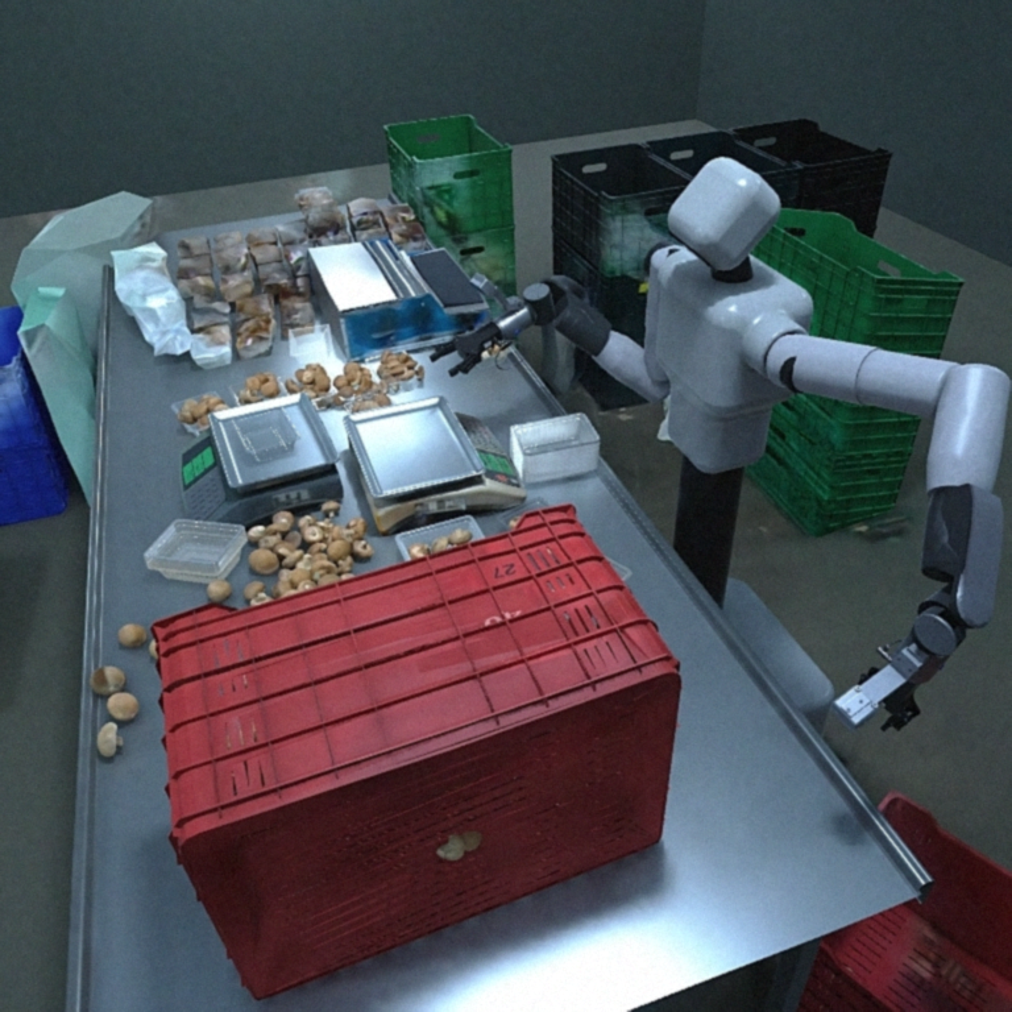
Let's figure out how wide the large red crate at (x=312, y=685) is. Tell me briefly.
Answer: The breadth of the large red crate at (x=312, y=685) is about 0.58 m.
What's the depth to the large red crate at (x=312, y=685)? Tell me briefly.
Answer: The large red crate at (x=312, y=685) sits 1.02 m from the camera.
